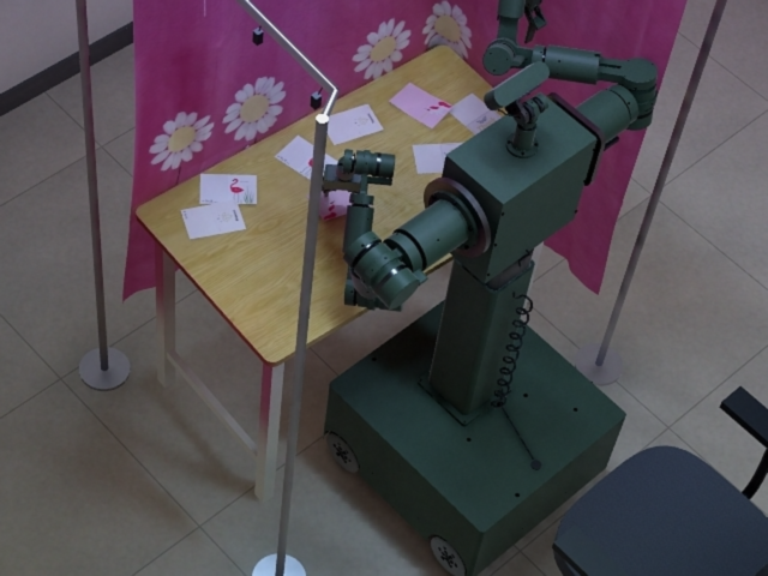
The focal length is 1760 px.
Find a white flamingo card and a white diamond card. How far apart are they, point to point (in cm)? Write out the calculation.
White flamingo card: at (246, 186), depth ≈ 435.4 cm
White diamond card: at (210, 219), depth ≈ 428.3 cm
Offset across the image ≈ 11.7 cm
Depth offset = 435.4 − 428.3 = 7.1 cm
Distance = √(offset across the image² + depth offset²) = √(11.7² + 7.1²) = 13.7 cm
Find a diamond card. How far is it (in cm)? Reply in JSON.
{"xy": [369, 123], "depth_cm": 451.4}
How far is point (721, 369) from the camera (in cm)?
507.1
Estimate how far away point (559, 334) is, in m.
5.092
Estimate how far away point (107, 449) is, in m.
4.727
